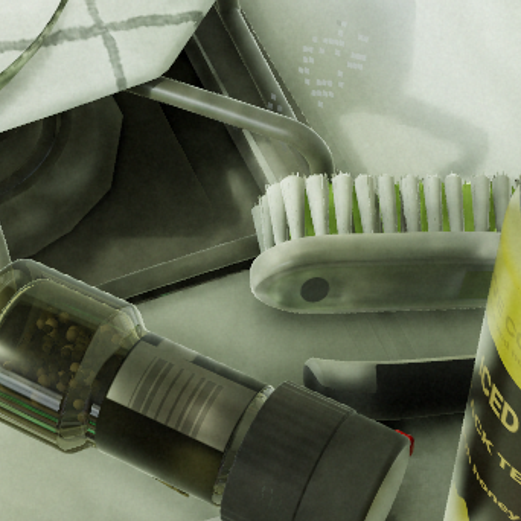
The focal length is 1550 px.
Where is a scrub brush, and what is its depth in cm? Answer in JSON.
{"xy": [421, 247], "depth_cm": 42.2}
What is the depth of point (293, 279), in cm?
43.2
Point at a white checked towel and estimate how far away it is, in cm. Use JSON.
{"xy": [89, 57], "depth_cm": 45.8}
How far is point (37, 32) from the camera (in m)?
0.46
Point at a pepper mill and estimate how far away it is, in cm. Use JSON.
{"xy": [306, 457], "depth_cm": 38.0}
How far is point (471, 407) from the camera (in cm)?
33.7
